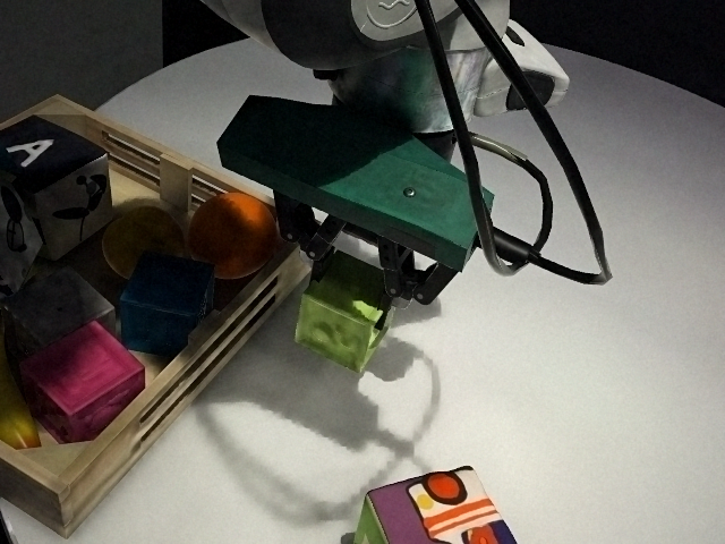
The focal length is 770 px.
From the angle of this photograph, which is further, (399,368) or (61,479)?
(399,368)

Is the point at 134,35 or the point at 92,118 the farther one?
the point at 134,35

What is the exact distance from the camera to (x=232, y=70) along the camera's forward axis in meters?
0.89

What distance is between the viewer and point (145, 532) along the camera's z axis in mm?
478

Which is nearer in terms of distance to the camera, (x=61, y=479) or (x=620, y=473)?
(x=61, y=479)

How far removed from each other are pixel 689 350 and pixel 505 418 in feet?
0.68

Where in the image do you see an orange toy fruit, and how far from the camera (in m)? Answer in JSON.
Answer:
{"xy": [215, 237], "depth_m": 0.594}

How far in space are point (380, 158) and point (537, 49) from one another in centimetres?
12.9

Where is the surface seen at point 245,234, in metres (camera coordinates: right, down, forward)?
(-0.091, -0.029, 0.596)

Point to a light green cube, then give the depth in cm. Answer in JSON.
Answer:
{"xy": [330, 325], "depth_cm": 53.6}

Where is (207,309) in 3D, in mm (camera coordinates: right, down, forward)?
(-121, 30, 601)

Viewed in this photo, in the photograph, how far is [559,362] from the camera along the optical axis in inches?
25.44

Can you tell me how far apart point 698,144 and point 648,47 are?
0.34m

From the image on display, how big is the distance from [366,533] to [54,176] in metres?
0.35

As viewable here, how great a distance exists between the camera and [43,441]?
50.4cm

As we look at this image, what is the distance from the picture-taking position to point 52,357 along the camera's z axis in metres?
0.49

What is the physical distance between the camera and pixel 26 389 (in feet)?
1.63

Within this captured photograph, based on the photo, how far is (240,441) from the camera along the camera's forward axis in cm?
53.7

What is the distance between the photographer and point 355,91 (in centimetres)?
39.2
